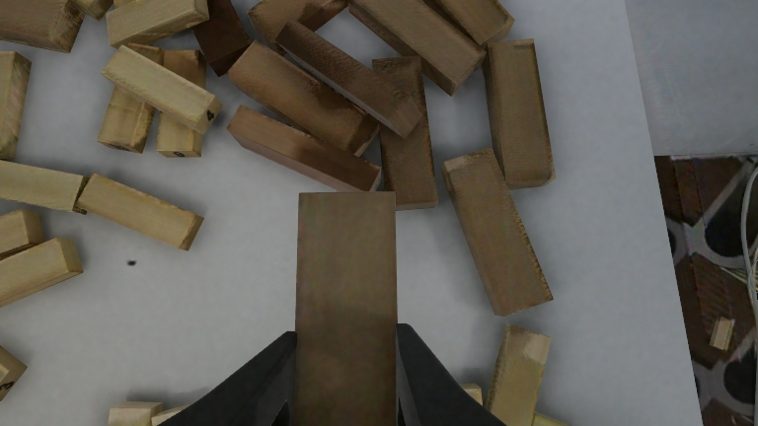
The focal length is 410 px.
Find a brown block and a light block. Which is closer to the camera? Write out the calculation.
Brown block: pixel (327, 326), depth: about 9.0 cm
Light block: pixel (520, 359), depth: about 16.8 cm
Comparison: 9.0 < 16.8
Closer to the camera: brown block
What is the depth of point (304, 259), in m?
0.09
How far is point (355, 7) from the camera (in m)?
0.20
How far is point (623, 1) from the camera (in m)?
0.21
